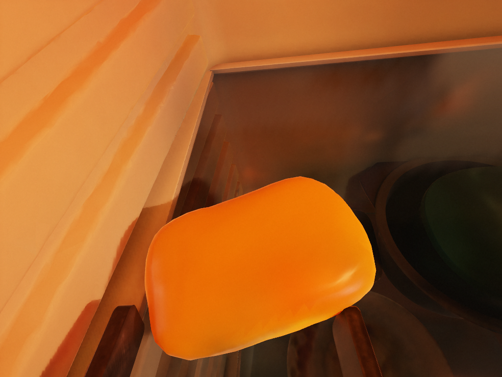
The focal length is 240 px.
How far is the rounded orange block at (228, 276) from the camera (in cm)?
9.9
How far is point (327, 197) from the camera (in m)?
0.113
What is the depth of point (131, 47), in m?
0.136
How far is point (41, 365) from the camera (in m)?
0.095
